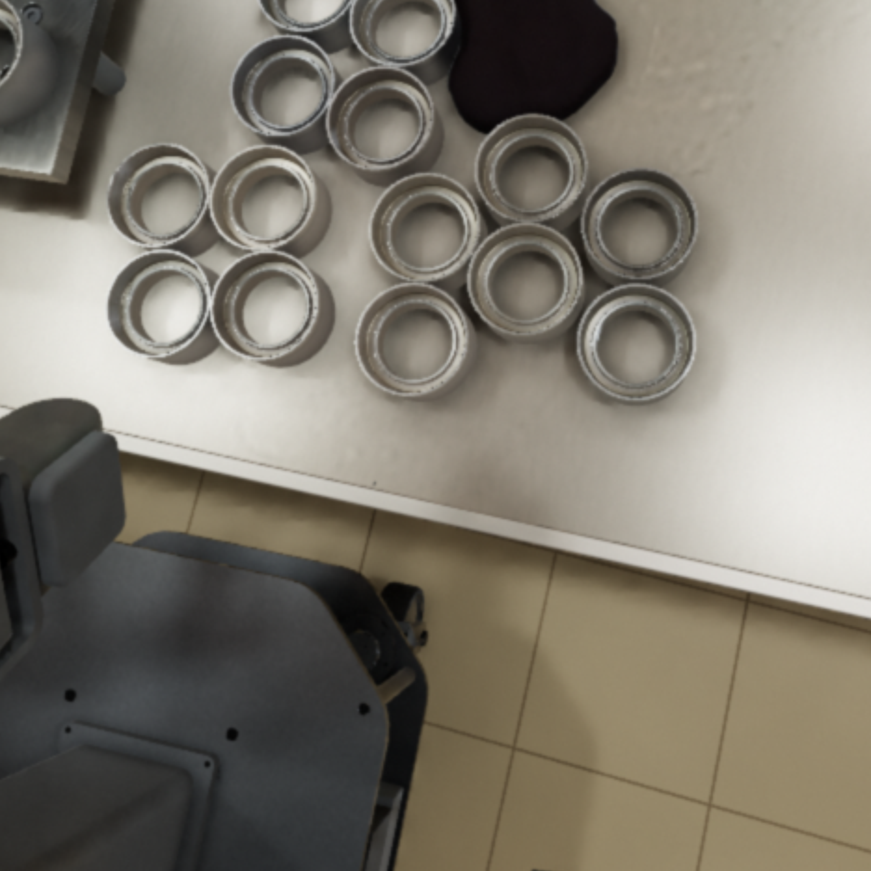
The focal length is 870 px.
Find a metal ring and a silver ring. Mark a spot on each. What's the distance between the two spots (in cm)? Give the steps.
Metal ring: pixel (590, 363), depth ≈ 52.4 cm
Silver ring: pixel (227, 289), depth ≈ 55.5 cm
Difference across the image ≈ 23.6 cm
Depth difference = 55.5 − 52.4 = 3.1 cm
Distance = √(difference across the image² + depth difference²) = √(23.6² + 3.1²) = 23.8 cm
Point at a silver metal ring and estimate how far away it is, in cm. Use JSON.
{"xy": [28, 71], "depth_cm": 49.8}
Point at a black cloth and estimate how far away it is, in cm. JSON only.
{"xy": [536, 45], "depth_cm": 56.2}
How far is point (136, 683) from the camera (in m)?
0.93
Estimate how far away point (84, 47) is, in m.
0.52
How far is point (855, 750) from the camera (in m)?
1.22
